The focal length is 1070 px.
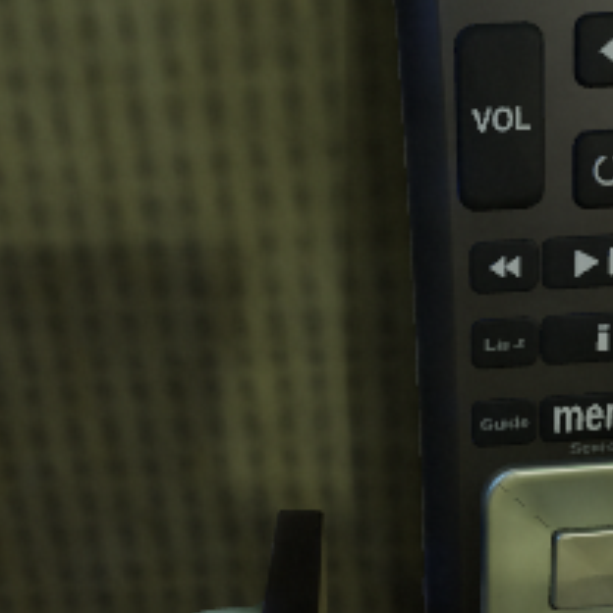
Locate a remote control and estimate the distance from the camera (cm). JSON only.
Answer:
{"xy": [611, 122], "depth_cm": 14.1}

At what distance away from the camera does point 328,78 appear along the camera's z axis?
158 mm

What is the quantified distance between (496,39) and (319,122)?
32mm

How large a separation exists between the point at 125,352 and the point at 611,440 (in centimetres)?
7.6

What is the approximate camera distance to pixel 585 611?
0.512 ft

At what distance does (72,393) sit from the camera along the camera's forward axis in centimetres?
17.2

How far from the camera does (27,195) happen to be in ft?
0.540

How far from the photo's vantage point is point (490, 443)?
5.86 inches

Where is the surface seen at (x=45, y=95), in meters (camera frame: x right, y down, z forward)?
(-0.037, -0.030, 0.161)

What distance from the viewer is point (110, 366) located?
0.171 meters

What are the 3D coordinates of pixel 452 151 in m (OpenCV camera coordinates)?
(0.019, -0.020, 0.141)

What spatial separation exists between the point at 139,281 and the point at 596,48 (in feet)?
0.244

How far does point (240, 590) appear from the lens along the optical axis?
18.1 cm

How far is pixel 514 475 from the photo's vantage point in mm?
148
